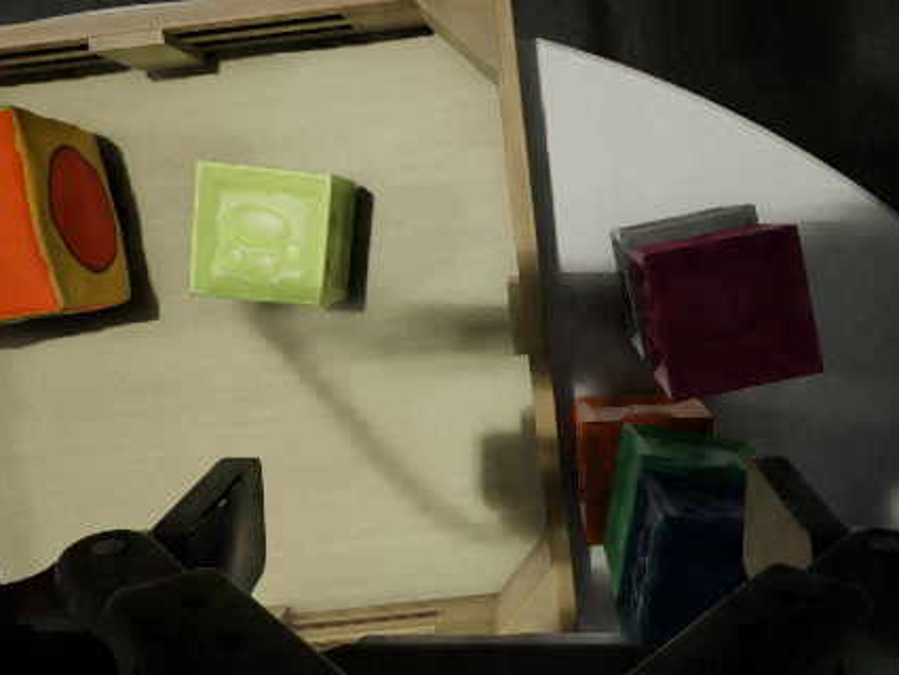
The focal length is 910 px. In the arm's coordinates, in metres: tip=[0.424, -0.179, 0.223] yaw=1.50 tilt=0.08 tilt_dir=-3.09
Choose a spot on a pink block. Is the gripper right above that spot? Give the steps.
Pink block: pixel (737, 294)
Where the gripper would land: (517, 340)
Offset right in the image: about 0.077 m
Offset up in the image: about 0.022 m
Image right, in the arm's axes = (cos(yaw), sin(yaw)) = (cos(1.50), sin(1.50)) = (0.071, 0.997)
Image up, in the arm's axes = (-sin(yaw), cos(yaw)) = (-0.997, 0.071)
Move = offset right * image right + offset up * image up = 0.077 * (0.071, 0.997) + 0.022 * (-0.997, 0.071) = (-0.016, 0.078) m
New position = tip + move = (0.424, -0.179) + (-0.016, 0.078) = (0.408, -0.101) m
Length of the move = sqrt((-0.016)^2 + 0.078^2) = 0.080 m
Lined up (within 0.02 m)? 0.080 >= 0.02, so no
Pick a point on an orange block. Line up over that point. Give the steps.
Orange block: pixel (598, 435)
Where the gripper would land: (517, 340)
Offset right in the image: about 0.033 m
Offset up in the image: about -0.041 m
Image right, in the arm's axes = (cos(yaw), sin(yaw)) = (cos(1.50), sin(1.50)) = (0.071, 0.997)
Image up, in the arm's axes = (-sin(yaw), cos(yaw)) = (-0.997, 0.071)
Move = offset right * image right + offset up * image up = 0.033 * (0.071, 0.997) + (-0.041) * (-0.997, 0.071) = (0.043, 0.030) m
New position = tip + move = (0.424, -0.179) + (0.043, 0.030) = (0.467, -0.149) m
Length of the move = sqrt(0.043^2 + 0.030^2) = 0.052 m
Lined up already (within 0.02 m)? 0.052 >= 0.02, so no
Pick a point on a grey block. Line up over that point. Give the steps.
Grey block: pixel (651, 237)
Where the gripper would land: (517, 340)
Offset right in the image: about 0.054 m
Offset up in the image: about 0.041 m
Image right, in the arm's axes = (cos(yaw), sin(yaw)) = (cos(1.50), sin(1.50)) = (0.071, 0.997)
Image up, in the arm's axes = (-sin(yaw), cos(yaw)) = (-0.997, 0.071)
Move = offset right * image right + offset up * image up = 0.054 * (0.071, 0.997) + 0.041 * (-0.997, 0.071) = (-0.037, 0.057) m
New position = tip + move = (0.424, -0.179) + (-0.037, 0.057) = (0.387, -0.122) m
Length of the move = sqrt((-0.037)^2 + 0.057^2) = 0.068 m
Lined up already (within 0.02 m)? 0.068 >= 0.02, so no
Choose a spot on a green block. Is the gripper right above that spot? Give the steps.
Green block: pixel (710, 458)
Where the gripper would land: (517, 340)
Offset right in the image: about 0.073 m
Offset up in the image: about -0.043 m
Image right, in the arm's axes = (cos(yaw), sin(yaw)) = (cos(1.50), sin(1.50)) = (0.071, 0.997)
Image up, in the arm's axes = (-sin(yaw), cos(yaw)) = (-0.997, 0.071)
Move = offset right * image right + offset up * image up = 0.073 * (0.071, 0.997) + (-0.043) * (-0.997, 0.071) = (0.048, 0.070) m
New position = tip + move = (0.424, -0.179) + (0.048, 0.070) = (0.472, -0.109) m
Length of the move = sqrt(0.048^2 + 0.070^2) = 0.085 m
Lined up (within 0.02 m)? 0.085 >= 0.02, so no
